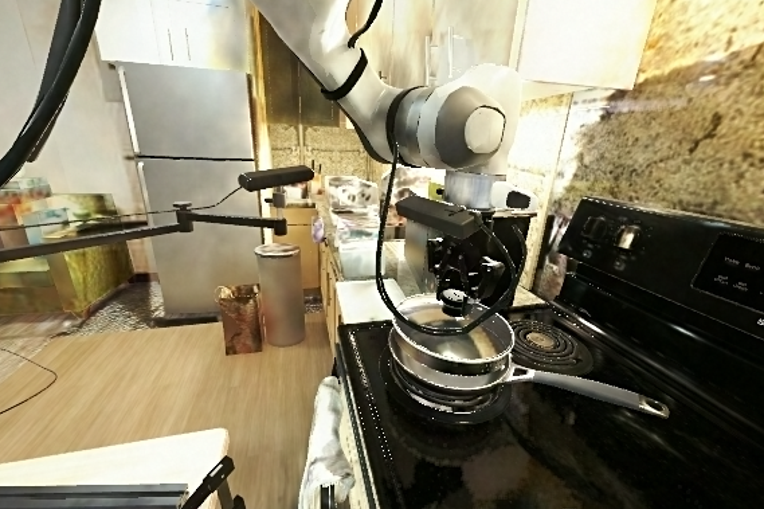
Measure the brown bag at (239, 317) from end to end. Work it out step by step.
Actual span ≈ 43.8 cm
Endpoints: (236, 284), (243, 352)
Apparent span = √((243 − 236)² + (352 − 284)²) = 68 px
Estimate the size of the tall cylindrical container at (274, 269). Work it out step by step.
Actual span ≈ 69.9 cm
Endpoints: (276, 243), (283, 347)
Apparent span = √((283 − 276)² + (347 − 243)²) = 104 px
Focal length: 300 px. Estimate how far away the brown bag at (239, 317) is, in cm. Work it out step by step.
Depth = focal length × actual span ÷ apparent span = 300 × 43.8 ÷ 68 = 193.2 cm
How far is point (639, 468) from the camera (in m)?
0.39
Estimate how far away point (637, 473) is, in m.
0.39
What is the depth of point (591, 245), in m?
0.68
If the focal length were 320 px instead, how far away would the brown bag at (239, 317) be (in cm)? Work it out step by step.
Depth = focal length × actual span ÷ apparent span = 320 × 43.8 ÷ 68 = 206.1 cm
